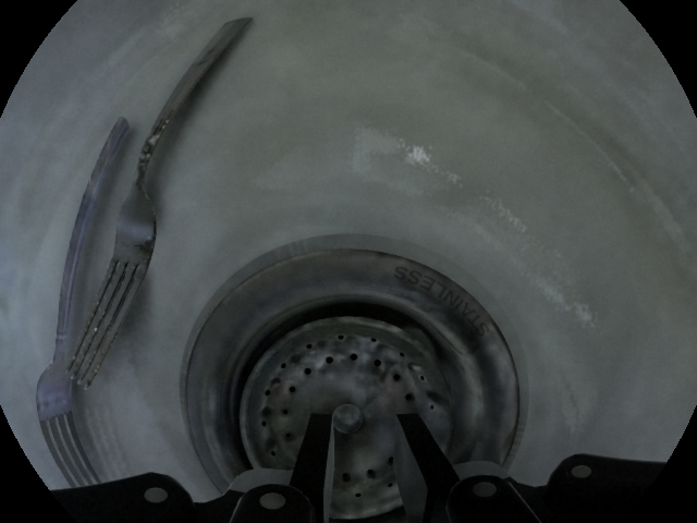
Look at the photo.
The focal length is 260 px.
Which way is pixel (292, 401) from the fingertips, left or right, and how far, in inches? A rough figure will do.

Best guess: 1 inch to the left.

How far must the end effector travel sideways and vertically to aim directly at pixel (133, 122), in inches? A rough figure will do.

About 5 inches to the left and 5 inches up.

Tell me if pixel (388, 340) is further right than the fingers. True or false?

true

